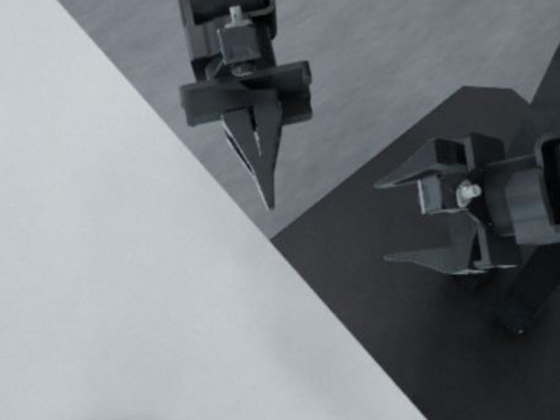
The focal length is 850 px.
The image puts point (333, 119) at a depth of 70.2in.
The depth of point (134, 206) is 34.2in.
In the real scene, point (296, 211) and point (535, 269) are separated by 25.4in, point to point.
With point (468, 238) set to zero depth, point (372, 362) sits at 6.5in.
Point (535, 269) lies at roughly 44.4in from the camera.
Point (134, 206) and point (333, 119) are 38.2in apart.
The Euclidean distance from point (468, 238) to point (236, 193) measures 43.3in.
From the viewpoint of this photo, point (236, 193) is 67.2in away.
